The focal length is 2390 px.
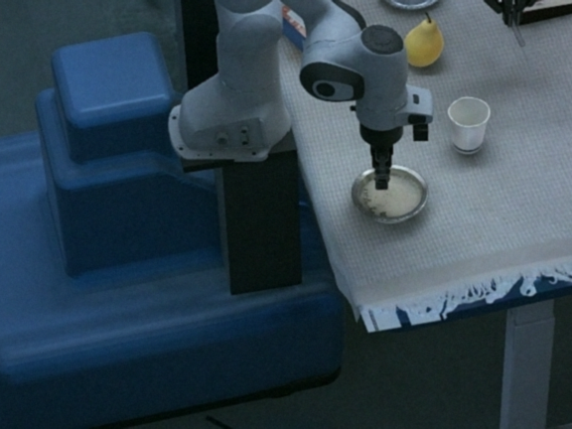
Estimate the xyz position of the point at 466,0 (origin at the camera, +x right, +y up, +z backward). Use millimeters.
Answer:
(348, 413, -4612)

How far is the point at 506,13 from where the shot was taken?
4355 millimetres

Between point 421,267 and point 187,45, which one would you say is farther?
point 187,45

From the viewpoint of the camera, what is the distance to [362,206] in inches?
165.86

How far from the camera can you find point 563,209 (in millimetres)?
4248

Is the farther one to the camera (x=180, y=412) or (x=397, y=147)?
(x=180, y=412)

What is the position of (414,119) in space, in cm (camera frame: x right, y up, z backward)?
(21.7, 16.0, -403.0)

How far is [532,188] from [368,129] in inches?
15.47

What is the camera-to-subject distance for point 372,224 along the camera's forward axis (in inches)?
166.74

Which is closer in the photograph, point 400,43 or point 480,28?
point 400,43

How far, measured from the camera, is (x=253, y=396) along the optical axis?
479.6 centimetres

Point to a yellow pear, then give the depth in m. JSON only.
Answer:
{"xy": [430, 43], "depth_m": 4.441}

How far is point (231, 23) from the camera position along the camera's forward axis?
4.056 meters

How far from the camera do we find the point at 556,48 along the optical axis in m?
4.518

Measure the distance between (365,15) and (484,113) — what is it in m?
0.394

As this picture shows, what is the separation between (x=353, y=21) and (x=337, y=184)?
1.282 feet

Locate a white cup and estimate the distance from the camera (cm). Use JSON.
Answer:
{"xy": [470, 137], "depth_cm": 429.9}

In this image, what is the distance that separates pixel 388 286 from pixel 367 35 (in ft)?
1.542

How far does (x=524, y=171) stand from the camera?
431.1cm
